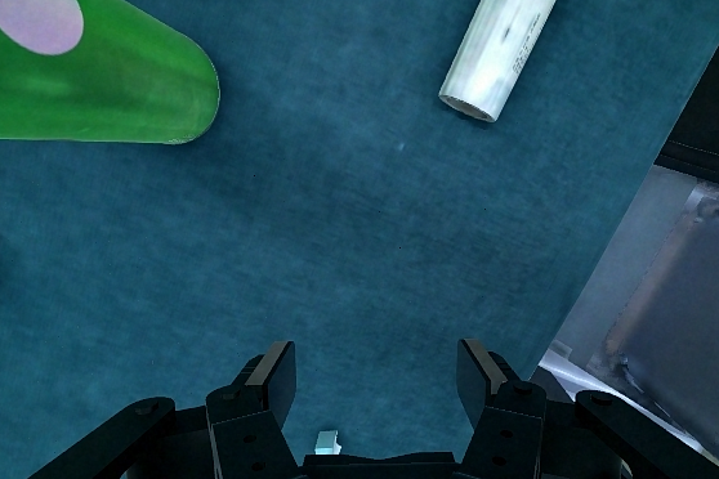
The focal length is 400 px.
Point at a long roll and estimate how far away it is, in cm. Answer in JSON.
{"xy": [508, 16], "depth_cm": 21.1}
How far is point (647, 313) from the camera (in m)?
0.437
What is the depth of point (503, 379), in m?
0.117
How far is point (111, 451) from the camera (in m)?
0.083
